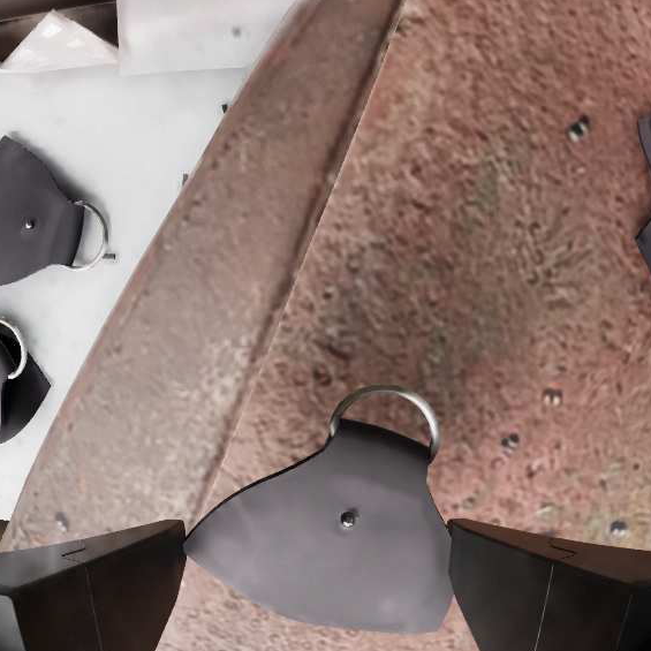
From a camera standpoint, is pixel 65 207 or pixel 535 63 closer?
pixel 535 63

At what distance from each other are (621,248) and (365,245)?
0.07 metres

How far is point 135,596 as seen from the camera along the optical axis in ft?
0.33

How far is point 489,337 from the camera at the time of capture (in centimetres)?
15.9

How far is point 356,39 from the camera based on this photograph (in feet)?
0.56

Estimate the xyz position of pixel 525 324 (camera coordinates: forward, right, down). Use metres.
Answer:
(0.159, 0.054, 0.000)

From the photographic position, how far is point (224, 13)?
18.6 centimetres

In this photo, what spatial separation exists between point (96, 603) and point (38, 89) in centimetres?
19.5

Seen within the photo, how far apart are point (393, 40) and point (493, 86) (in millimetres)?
29

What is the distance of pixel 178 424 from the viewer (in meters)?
0.19

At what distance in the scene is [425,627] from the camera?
0.450ft

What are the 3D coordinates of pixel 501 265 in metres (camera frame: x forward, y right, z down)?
(0.156, 0.046, -0.016)

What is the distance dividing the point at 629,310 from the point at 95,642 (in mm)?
153

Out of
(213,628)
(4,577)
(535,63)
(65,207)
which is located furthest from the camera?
(65,207)

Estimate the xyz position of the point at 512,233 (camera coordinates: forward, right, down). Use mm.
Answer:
(154, 49, -24)

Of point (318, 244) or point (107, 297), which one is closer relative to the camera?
point (318, 244)

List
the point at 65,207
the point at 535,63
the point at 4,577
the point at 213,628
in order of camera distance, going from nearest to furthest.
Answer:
the point at 4,577 < the point at 535,63 < the point at 213,628 < the point at 65,207

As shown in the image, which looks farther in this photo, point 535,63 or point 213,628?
point 213,628

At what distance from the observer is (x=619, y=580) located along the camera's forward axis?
0.226ft

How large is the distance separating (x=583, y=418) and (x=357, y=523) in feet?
0.25

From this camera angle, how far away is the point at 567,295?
15.8cm

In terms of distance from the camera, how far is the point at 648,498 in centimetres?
17.0

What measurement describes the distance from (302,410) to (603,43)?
0.13 meters
